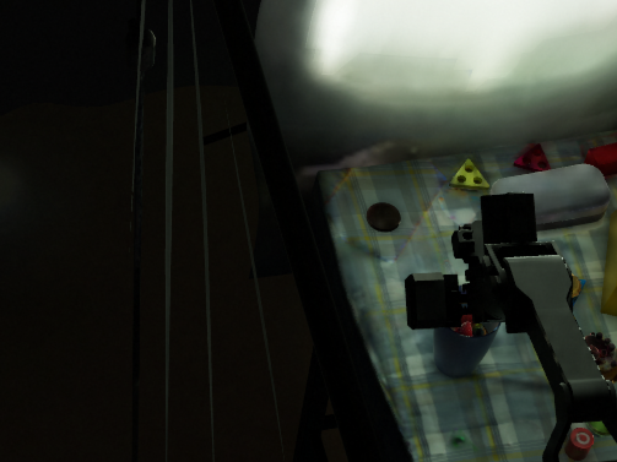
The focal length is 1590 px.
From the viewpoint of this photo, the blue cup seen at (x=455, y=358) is 1.87 m away.
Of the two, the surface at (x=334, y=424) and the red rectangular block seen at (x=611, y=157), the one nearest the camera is the red rectangular block seen at (x=611, y=157).
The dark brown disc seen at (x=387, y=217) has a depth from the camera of 2.06 m.
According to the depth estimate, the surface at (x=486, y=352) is 1.88 m from the camera.
